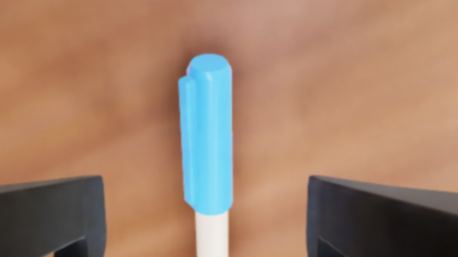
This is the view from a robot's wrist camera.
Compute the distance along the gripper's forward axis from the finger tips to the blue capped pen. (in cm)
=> 1.4 centimetres
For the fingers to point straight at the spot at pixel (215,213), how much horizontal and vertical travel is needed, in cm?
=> 0.1 centimetres to the right / 1.0 centimetres down
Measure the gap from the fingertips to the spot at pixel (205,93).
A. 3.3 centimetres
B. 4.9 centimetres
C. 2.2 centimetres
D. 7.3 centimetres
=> C. 2.2 centimetres
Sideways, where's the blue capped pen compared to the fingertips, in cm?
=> 0.2 centimetres to the left
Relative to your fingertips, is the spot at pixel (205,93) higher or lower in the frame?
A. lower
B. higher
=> B. higher
